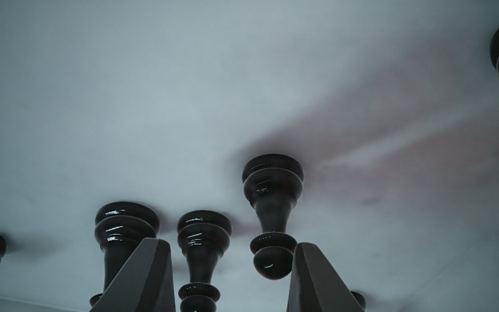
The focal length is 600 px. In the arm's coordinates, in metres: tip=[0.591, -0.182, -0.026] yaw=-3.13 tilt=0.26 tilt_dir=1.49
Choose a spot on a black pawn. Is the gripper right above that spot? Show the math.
Black pawn: at (284, 184)
Where the gripper would land: (234, 168)
Gap right in the picture ≈ 0.010 m
Gap up in the picture ≈ 0.003 m
Picture right, in the arm's axes = (cos(yaw), sin(yaw)) = (cos(-3.13), sin(-3.13)) = (-1.000, -0.012)
Picture up, in the arm's axes = (-sin(yaw), cos(yaw)) = (0.012, -1.000)
Move = gap right × picture right + gap up × picture up = 0.010 × (-1.000, -0.012) + 0.003 × (0.012, -1.000) = (-0.010, -0.003) m
Target = tip + move = (0.591, -0.182) + (-0.010, -0.003) = (0.581, -0.185) m
Length of the move = √((-0.010)² + (-0.003)²) = 0.010 m
Lined up (within 0.02 m)? 0.010 < 0.02, so yes
